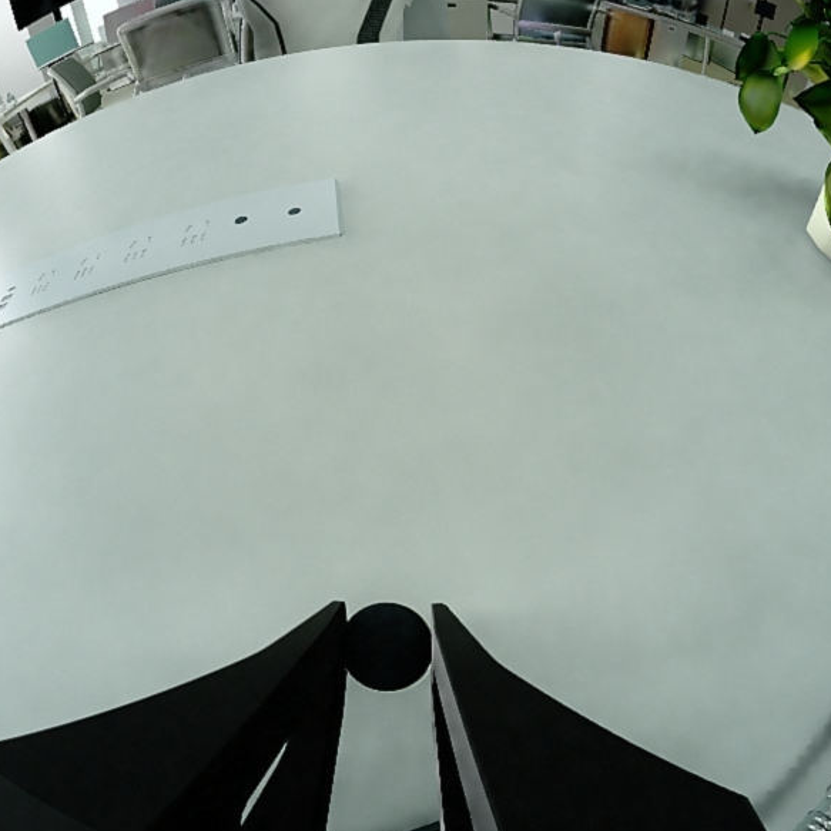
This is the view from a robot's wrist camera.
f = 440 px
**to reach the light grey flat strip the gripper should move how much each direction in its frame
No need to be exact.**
16 cm left, 12 cm up and 17 cm forward, relative to the hand.

